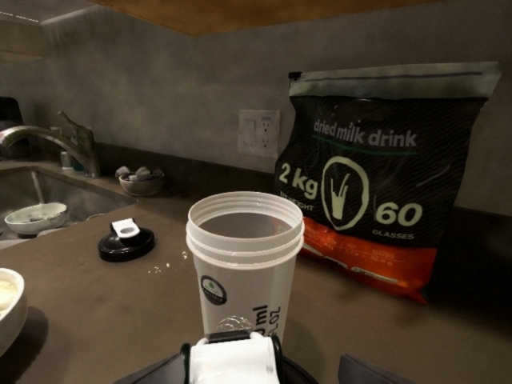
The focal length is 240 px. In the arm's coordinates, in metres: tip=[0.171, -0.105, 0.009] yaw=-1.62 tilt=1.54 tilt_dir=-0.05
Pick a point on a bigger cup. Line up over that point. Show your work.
Bigger cup: at (246, 292)
Going straight down, the gripper lands at: (260, 382)
Error right in the image ≈ -0.007 m
Error up in the image ≈ 0.071 m
Image right, in the arm's axes = (cos(yaw), sin(yaw)) = (cos(-1.62), sin(-1.62)) = (-0.049, -0.999)
Image up, in the arm's axes = (-sin(yaw), cos(yaw)) = (0.999, -0.049)
Move = error right * image right + error up * image up = -0.007 * (-0.049, -0.999) + 0.071 * (0.999, -0.049) = (0.071, 0.004) m
Goal = tip + move = (0.171, -0.105) + (0.071, 0.004) = (0.242, -0.101) m
Length of the move = sqrt(0.071^2 + 0.004^2) = 0.071 m
Lined up already (within 0.02 m)? 0.071 >= 0.02, so no
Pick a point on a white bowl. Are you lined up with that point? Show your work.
White bowl: at (11, 318)
Going straight down, the gripper lands at: (260, 382)
Error right in the image ≈ -0.238 m
Error up in the image ≈ 0.119 m
Image right, in the arm's axes = (cos(yaw), sin(yaw)) = (cos(-1.62), sin(-1.62)) = (-0.049, -0.999)
Image up, in the arm's axes = (-sin(yaw), cos(yaw)) = (0.999, -0.049)
Move = error right * image right + error up * image up = -0.238 * (-0.049, -0.999) + 0.119 * (0.999, -0.049) = (0.131, 0.232) m
Goal = tip + move = (0.171, -0.105) + (0.131, 0.232) = (0.302, 0.127) m
Length of the move = sqrt(0.131^2 + 0.232^2) = 0.266 m
Lined up (within 0.02 m)? 0.266 >= 0.02, so no
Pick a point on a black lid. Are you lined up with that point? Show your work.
Black lid: at (128, 237)
Going straight down, the gripper lands at: (260, 382)
Error right in the image ≈ -0.218 m
Error up in the image ≈ 0.302 m
Image right, in the arm's axes = (cos(yaw), sin(yaw)) = (cos(-1.62), sin(-1.62)) = (-0.049, -0.999)
Image up, in the arm's axes = (-sin(yaw), cos(yaw)) = (0.999, -0.049)
Move = error right * image right + error up * image up = -0.218 * (-0.049, -0.999) + 0.302 * (0.999, -0.049) = (0.312, 0.203) m
Goal = tip + move = (0.171, -0.105) + (0.312, 0.203) = (0.483, 0.098) m
Length of the move = sqrt(0.312^2 + 0.203^2) = 0.372 m
Lined up (within 0.02 m)? 0.372 >= 0.02, so no
